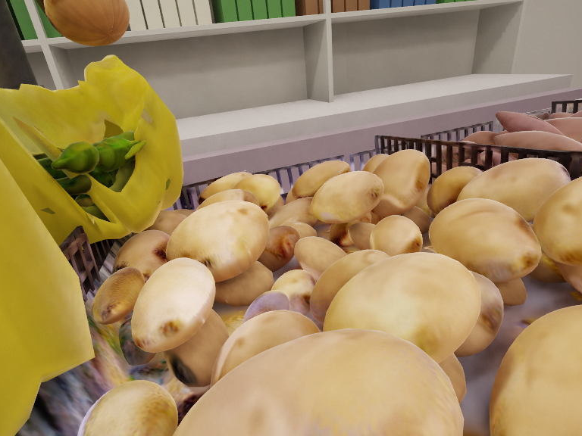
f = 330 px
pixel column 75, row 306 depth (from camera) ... 187 mm
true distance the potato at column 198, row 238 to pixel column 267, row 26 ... 1815 mm
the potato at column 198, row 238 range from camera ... 290 mm
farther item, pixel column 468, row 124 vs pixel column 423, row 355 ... pixel column 468, row 124
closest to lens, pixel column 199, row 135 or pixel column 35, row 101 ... pixel column 35, row 101
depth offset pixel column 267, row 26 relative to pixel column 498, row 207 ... 1508 mm
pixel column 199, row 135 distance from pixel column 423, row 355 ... 1438 mm
